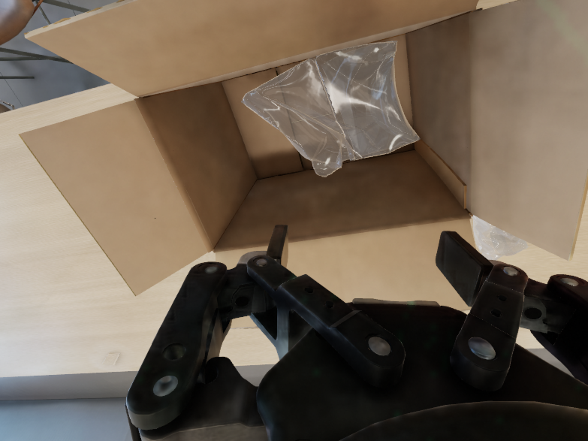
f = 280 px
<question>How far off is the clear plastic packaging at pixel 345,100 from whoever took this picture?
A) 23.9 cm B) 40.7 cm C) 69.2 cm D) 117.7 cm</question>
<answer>B</answer>
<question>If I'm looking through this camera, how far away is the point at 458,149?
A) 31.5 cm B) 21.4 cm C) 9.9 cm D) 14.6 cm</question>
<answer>A</answer>
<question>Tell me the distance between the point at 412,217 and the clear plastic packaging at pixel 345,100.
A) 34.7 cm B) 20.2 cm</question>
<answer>B</answer>
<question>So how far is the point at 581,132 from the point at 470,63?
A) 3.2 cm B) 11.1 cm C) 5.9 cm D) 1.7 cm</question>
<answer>B</answer>
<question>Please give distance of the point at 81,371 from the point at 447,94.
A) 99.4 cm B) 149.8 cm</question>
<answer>B</answer>
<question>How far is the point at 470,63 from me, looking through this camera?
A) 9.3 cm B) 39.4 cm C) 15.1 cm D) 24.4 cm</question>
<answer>D</answer>
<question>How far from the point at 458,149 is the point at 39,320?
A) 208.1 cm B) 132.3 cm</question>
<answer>B</answer>
